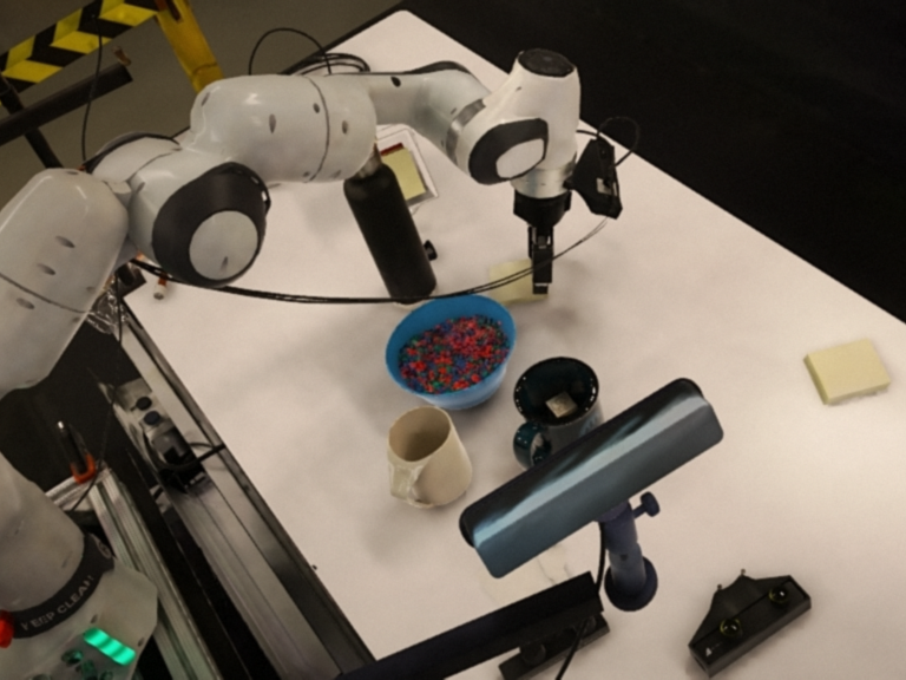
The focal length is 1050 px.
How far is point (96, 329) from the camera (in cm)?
285.3
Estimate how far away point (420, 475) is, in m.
1.231
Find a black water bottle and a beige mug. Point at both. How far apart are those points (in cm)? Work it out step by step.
Black water bottle: pixel (383, 209), depth: about 138.2 cm
Beige mug: pixel (415, 453), depth: about 130.8 cm
Gap in the image plane: about 31.9 cm
Depth gap = 138.2 - 130.8 = 7.4 cm
Total distance = sqrt(gap in the image plane^2 + depth gap^2) = sqrt(31.9^2 + 7.4^2) = 32.7 cm
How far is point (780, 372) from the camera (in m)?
1.314
